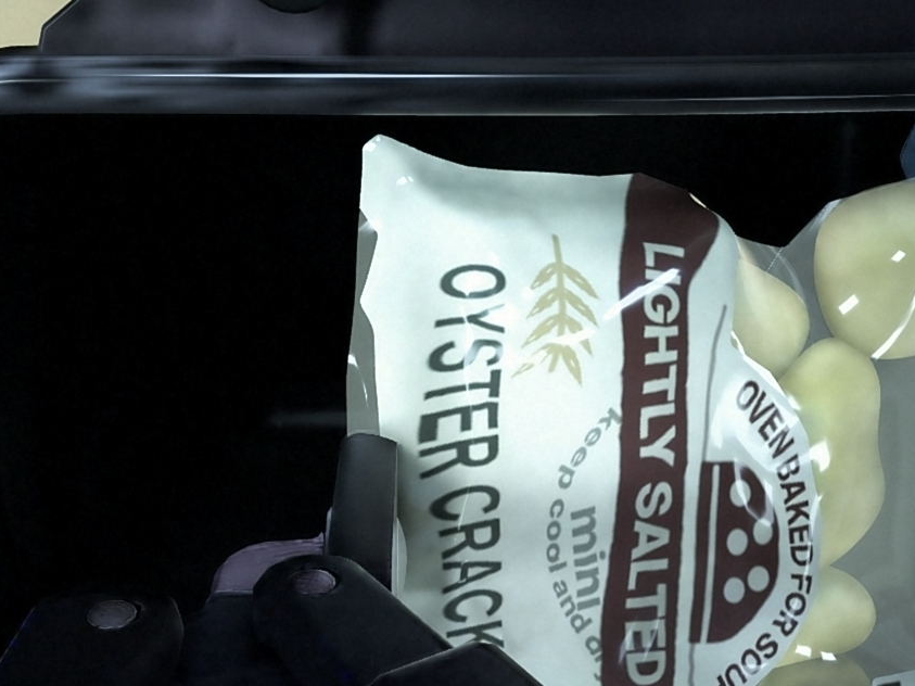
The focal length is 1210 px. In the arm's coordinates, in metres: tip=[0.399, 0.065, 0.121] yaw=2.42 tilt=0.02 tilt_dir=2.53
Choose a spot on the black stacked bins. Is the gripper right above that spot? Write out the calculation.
Black stacked bins: at (75, 236)
Going straight down, the gripper lands at: (564, 245)
Gap right in the image ≈ -0.097 m
Gap up in the image ≈ 0.016 m
Image right, in the arm's axes = (cos(yaw), sin(yaw)) = (cos(2.42), sin(2.42)) = (-0.751, 0.661)
Image up, in the arm's axes = (-sin(yaw), cos(yaw)) = (-0.661, -0.751)
Move = gap right × image right + gap up × image up = -0.097 × (-0.751, 0.661) + 0.016 × (-0.661, -0.751) = (0.062, -0.076) m
Goal = tip + move = (0.399, 0.065) + (0.062, -0.076) = (0.461, -0.011) m
Length of the move = √(0.062² + (-0.076)²) = 0.098 m
Lined up (within 0.02 m)? 0.098 ≥ 0.02, so no
